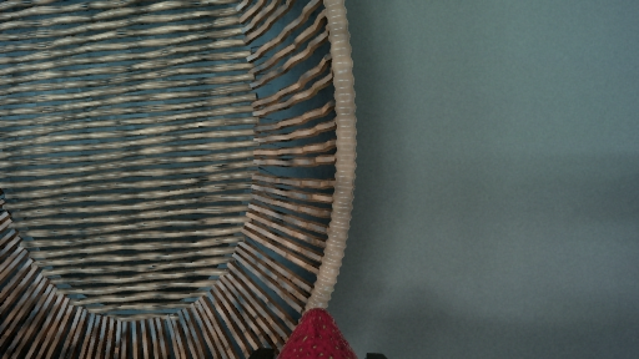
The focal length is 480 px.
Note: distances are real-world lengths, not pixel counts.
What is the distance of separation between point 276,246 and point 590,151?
0.136 meters

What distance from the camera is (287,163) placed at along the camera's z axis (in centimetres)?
19.9

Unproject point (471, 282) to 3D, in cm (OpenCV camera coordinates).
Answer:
(6.6, 4.5, 20.9)

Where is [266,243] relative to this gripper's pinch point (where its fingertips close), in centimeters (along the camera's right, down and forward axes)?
(-2.3, -3.9, 4.9)

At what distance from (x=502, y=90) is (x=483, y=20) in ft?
0.098

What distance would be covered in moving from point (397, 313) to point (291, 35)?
12.8 cm

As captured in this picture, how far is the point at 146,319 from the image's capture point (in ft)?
0.724

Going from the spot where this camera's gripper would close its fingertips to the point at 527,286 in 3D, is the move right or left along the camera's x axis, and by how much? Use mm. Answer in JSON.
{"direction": "right", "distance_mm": 89}

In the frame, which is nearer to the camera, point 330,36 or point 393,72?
point 330,36

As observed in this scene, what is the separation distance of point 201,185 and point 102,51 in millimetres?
73

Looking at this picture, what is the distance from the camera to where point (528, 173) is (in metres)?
0.202

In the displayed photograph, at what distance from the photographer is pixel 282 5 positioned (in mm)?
192

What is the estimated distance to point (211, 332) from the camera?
8.29 inches

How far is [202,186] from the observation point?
0.212 m

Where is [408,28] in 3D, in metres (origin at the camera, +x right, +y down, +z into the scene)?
(0.037, -0.064, 0.202)

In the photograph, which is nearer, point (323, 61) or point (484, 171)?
point (323, 61)

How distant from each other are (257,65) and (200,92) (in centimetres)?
2.8

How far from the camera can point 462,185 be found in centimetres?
20.6

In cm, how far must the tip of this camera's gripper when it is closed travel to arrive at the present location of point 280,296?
4.9

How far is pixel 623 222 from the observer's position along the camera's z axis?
0.200m

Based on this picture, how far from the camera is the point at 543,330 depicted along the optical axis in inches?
8.17

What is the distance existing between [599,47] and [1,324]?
0.282 meters

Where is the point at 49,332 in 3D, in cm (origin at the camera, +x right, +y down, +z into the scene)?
(-12.2, 6.9, 21.8)

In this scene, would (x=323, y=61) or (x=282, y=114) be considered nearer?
(x=323, y=61)
